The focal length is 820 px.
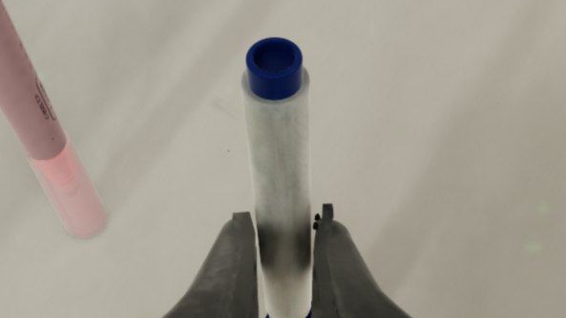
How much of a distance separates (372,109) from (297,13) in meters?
0.05

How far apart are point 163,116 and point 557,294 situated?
0.449 feet

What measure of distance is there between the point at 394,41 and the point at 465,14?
0.095 feet

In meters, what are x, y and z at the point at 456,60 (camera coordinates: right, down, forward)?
(0.060, -0.034, 0.280)

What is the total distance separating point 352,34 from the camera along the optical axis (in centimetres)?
29.0

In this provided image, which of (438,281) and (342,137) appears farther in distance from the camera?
(342,137)

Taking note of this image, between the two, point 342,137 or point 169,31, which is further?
point 169,31

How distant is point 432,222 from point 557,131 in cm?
5.4

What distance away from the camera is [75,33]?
0.30 metres

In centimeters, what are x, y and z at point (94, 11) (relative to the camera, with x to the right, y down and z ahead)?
(-7.0, -5.4, 30.3)

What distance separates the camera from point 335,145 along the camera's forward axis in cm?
26.4

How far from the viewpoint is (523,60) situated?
0.914ft

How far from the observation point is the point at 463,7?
294 millimetres

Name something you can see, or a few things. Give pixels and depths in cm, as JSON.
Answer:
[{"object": "clear pink pen cap", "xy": [68, 189], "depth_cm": 22.8}, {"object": "white pen", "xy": [278, 228], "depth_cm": 13.3}]

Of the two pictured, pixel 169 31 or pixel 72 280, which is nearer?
pixel 72 280

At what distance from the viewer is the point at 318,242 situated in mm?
126

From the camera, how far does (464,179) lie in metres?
0.25

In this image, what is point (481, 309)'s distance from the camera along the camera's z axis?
229mm
